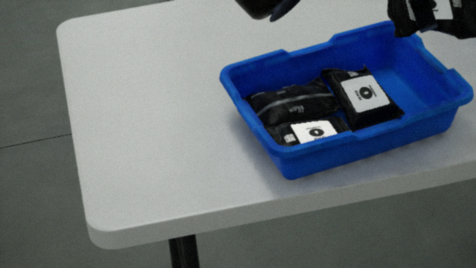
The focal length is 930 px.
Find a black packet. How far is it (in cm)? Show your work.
Position in the image: (366, 98)
Endpoints: (339, 104), (379, 83)
Apparent span = sqrt((379 - 339)^2 + (104 - 83)^2) = 45 px
True span ≈ 7.2 cm
Distance from the camera = focal length * true span / apparent span = 930 * 7.2 / 45 = 148.8 cm
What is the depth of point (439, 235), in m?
2.276
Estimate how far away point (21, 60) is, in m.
3.014
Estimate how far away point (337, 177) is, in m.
1.332
